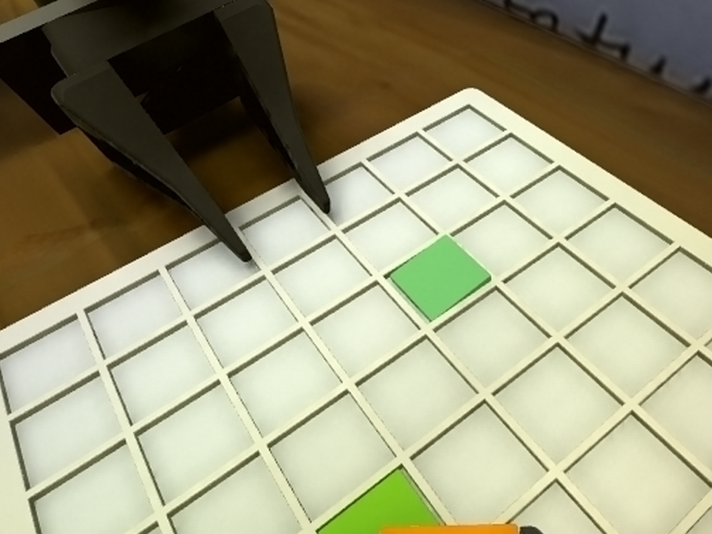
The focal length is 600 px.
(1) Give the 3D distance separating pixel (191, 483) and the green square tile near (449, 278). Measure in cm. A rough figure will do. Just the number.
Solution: 10
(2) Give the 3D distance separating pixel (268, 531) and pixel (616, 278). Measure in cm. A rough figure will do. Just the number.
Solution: 13
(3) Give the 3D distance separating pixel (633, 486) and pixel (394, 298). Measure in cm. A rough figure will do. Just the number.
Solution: 9
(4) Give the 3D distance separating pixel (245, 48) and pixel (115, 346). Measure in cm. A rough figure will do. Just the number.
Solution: 11
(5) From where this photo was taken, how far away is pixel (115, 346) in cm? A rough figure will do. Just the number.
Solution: 23
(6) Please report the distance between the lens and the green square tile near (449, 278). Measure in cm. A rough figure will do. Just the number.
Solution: 21
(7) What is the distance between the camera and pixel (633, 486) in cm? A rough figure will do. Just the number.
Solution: 15
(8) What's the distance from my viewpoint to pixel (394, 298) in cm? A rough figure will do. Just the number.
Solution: 21
